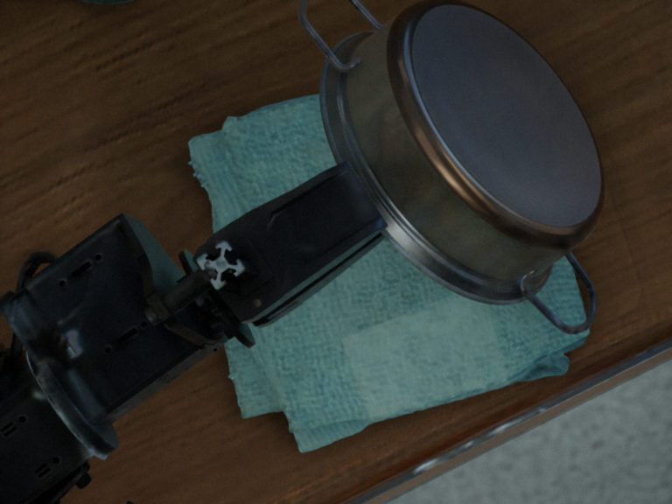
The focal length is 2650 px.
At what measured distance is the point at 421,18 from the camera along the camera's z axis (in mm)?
795

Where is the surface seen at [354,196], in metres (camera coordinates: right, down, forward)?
(0.005, -0.016, 0.770)

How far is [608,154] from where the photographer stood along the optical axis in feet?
2.88

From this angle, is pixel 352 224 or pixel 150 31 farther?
pixel 150 31

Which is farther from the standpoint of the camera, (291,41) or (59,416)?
(291,41)

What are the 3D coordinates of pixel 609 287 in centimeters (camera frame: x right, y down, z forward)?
(9.0, 1.2, 87.3)

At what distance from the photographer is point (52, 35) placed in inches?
35.24

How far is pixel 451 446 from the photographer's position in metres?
0.88

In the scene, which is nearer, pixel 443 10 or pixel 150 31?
pixel 443 10

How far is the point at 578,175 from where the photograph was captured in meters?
0.81

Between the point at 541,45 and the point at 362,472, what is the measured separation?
0.506ft

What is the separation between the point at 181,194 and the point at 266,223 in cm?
12.5

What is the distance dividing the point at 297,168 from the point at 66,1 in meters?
0.10

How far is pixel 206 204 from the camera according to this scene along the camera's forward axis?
34.85 inches

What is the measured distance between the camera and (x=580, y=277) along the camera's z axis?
0.83 m

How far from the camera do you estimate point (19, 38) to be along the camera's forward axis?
89.6cm

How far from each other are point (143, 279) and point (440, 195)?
0.09 metres

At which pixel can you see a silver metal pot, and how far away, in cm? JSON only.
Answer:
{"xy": [483, 109], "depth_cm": 79.2}
